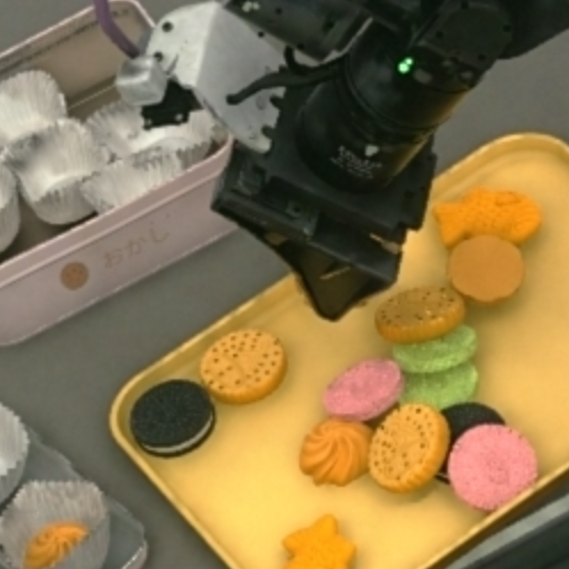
the orange round cookie located at (421,435) observed depth (m):
1.29
the pink round cookie located at (366,391) observed depth (m):
1.34
sensor-to-surface at (51,330) distance (m):
1.46
the orange scalloped cookie located at (334,444) distance from lens (m):
1.32
